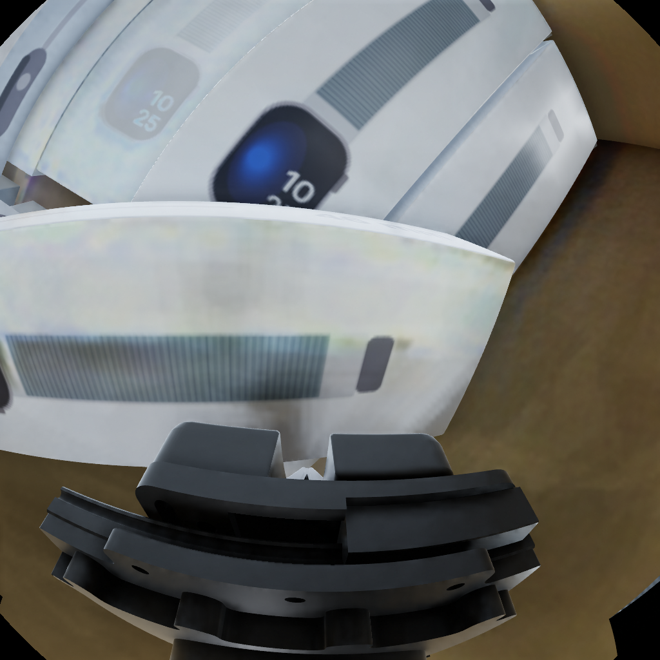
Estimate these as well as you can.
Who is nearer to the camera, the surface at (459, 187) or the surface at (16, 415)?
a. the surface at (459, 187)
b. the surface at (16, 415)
b
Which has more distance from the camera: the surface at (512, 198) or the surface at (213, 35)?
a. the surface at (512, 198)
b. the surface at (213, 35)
a
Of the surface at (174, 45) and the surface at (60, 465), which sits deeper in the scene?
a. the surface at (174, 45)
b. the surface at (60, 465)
b
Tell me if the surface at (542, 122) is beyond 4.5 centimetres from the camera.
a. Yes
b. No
a
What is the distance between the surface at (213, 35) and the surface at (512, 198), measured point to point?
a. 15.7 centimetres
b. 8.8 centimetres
a
